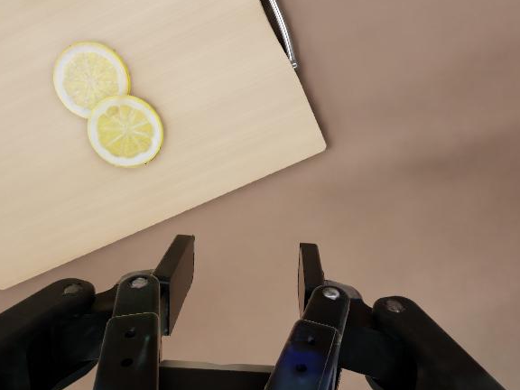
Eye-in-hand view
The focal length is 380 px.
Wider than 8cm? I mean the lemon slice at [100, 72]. no
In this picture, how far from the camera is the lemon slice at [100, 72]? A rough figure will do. approx. 30cm
